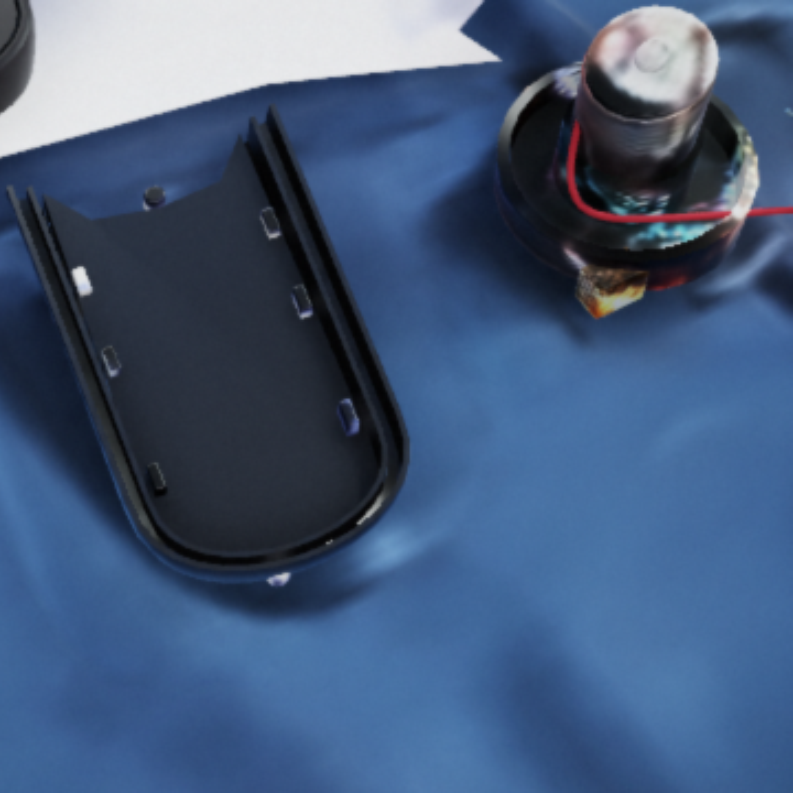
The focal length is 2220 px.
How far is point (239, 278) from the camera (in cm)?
44.4
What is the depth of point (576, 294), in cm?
44.9
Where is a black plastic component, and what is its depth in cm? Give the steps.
Position in the image: (183, 357)
Endpoints: (86, 408), (356, 306)
Span in the image = √((356 - 86)² + (408 - 306)²) = 289 px
Actual span ≈ 5.7 cm
Distance = focal length × actual span / span in the image = 2220 × 5.7 / 289 = 43.8 cm
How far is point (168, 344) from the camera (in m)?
0.44
